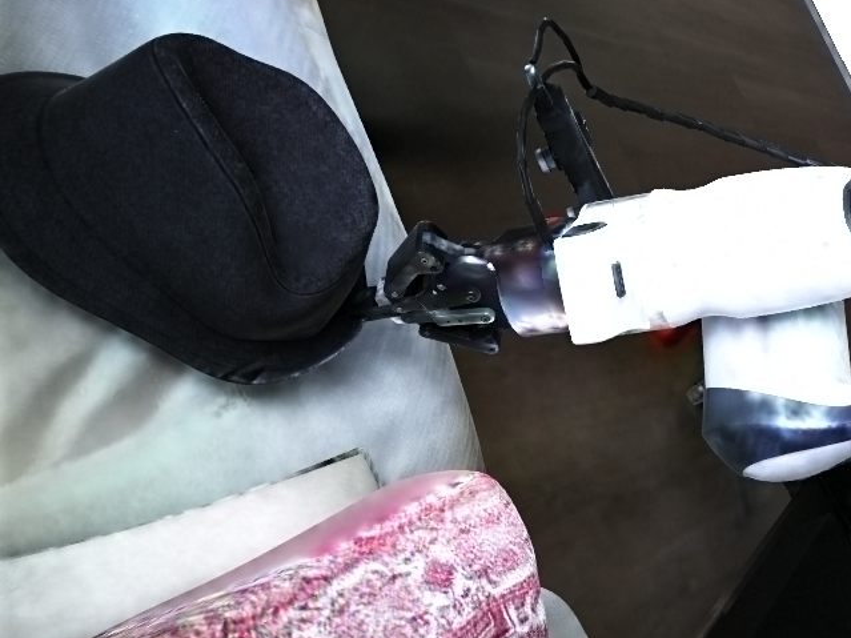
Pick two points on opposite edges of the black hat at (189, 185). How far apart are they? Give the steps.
Actual span ≈ 19.9 cm
Opposite edges: (189, 33), (189, 365)
Apparent span = 365 - 33 = 332 px
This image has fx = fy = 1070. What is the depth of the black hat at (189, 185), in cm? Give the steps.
Distance = focal length * actual span / apparent span = 1070 * 19.9 / 332 = 64.1 cm
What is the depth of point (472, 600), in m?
0.55
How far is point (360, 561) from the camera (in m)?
0.53
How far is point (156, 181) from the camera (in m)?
0.62
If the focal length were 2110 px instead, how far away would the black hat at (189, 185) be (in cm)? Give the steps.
Distance = focal length * actual span / apparent span = 2110 * 19.9 / 332 = 126.5 cm
